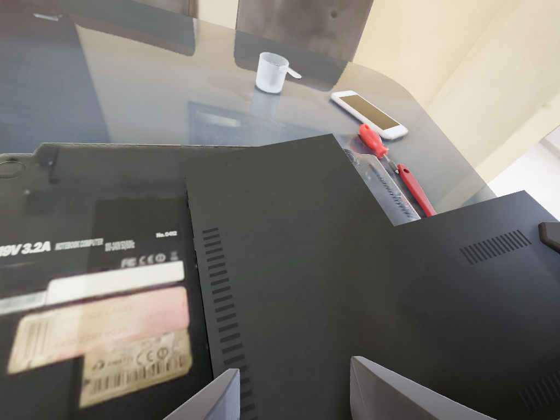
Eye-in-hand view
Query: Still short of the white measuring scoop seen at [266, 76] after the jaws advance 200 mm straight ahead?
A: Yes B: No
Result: A: Yes
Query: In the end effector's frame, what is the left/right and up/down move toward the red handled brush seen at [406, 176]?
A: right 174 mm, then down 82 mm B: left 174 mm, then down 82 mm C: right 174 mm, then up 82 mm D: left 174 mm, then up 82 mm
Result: C: right 174 mm, then up 82 mm
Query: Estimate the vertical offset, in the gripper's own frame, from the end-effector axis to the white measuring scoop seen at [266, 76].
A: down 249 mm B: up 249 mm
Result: B: up 249 mm
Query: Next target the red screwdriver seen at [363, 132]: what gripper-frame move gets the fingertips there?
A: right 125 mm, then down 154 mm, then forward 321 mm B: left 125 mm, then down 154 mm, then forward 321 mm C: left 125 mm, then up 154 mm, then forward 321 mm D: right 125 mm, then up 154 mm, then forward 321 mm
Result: D: right 125 mm, then up 154 mm, then forward 321 mm
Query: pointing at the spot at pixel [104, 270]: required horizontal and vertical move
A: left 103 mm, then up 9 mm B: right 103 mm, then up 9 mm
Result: A: left 103 mm, then up 9 mm
